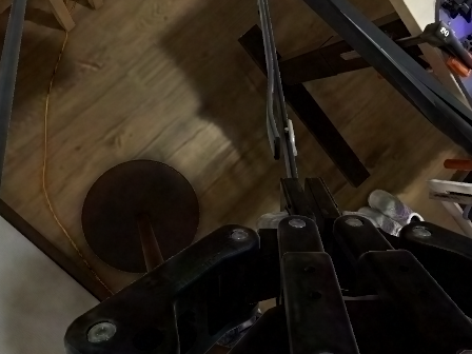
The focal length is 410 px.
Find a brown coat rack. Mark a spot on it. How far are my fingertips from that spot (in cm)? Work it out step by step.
Where the fingertips would meet: pixel (298, 200), depth ≈ 17.0 cm
Brown coat rack: pixel (129, 225), depth ≈ 138.0 cm
Forward = object depth - fingertip depth = 138.0 - 17.0 = 121.0 cm
Right of the fingertips ≈ -38.9 cm
Down from the fingertips ≈ 16.9 cm
Distance = √(forward² + right² + down²) = √(121.0² + (-38.9)² + 16.9²) = 128.2 cm
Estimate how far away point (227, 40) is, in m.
1.432
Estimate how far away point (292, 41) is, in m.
1.499
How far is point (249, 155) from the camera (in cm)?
149.6
